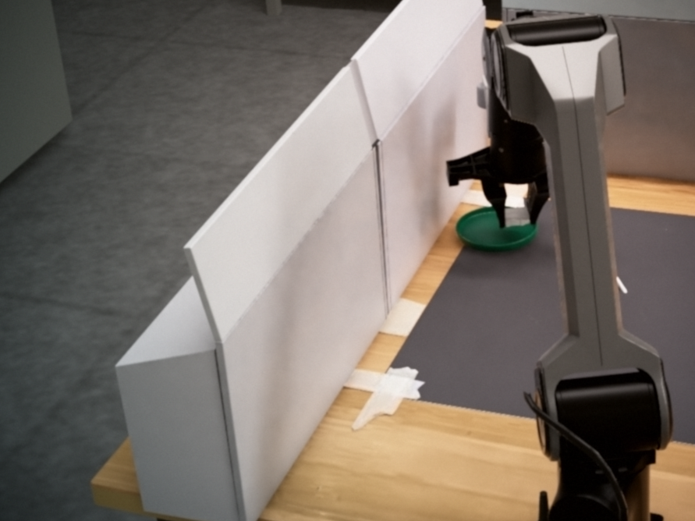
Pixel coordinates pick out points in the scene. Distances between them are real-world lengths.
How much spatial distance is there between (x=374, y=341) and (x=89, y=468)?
1206 millimetres

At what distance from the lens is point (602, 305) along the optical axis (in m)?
1.24

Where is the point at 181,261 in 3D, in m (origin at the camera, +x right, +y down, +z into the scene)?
(-0.327, 0.002, 3.261)

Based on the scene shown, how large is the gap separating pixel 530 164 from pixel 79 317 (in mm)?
1632

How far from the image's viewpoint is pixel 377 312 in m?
1.61

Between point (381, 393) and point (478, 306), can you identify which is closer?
point (381, 393)

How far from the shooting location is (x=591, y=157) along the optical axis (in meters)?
1.24

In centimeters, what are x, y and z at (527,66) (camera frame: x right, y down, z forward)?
(13.9, -14.9, 127.3)

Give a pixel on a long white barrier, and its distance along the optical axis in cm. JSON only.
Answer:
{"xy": [285, 228], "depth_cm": 137.9}

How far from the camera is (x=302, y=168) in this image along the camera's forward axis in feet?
4.63

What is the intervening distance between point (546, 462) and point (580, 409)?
0.661 feet

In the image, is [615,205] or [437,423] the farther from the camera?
[615,205]

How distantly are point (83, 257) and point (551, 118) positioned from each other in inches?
85.37

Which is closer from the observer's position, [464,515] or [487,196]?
[464,515]

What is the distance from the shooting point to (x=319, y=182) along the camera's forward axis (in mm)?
1439

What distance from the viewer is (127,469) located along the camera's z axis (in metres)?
1.47

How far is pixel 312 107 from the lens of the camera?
4.715 ft

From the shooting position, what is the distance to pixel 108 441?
2.76 metres
